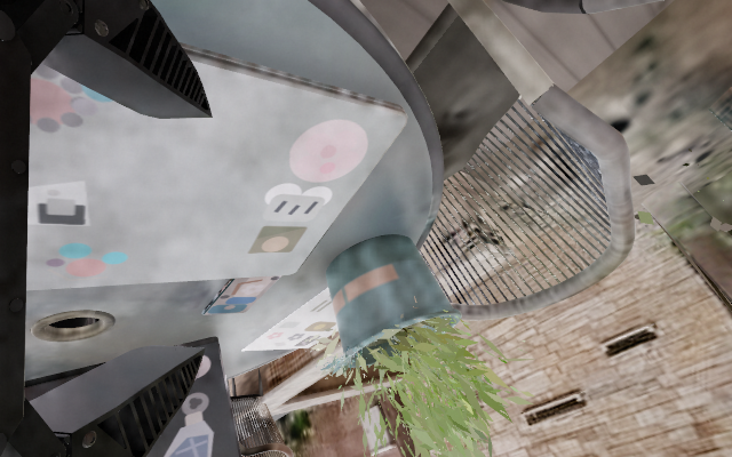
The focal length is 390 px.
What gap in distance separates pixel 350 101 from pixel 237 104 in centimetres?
6.8

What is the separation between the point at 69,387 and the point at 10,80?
9.7 centimetres

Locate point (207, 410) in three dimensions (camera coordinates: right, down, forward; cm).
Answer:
(-17.6, 20.2, 43.3)

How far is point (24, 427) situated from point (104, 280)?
25.0 cm

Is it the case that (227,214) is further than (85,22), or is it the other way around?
(227,214)

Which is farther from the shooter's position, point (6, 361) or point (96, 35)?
point (96, 35)

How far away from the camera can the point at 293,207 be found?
309mm

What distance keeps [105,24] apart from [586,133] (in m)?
0.515

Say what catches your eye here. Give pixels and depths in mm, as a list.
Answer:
- green plant (379, 278): 417 mm

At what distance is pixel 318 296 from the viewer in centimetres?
53.8

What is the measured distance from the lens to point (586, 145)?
1.629 feet

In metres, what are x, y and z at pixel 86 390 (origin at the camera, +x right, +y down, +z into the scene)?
(-0.086, 0.050, 0.120)

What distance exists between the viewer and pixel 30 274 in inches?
10.45

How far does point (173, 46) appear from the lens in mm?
133

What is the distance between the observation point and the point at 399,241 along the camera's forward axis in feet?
1.487

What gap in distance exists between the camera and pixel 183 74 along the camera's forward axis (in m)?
0.137

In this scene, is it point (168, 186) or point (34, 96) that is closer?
point (34, 96)

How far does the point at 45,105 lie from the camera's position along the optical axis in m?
0.178
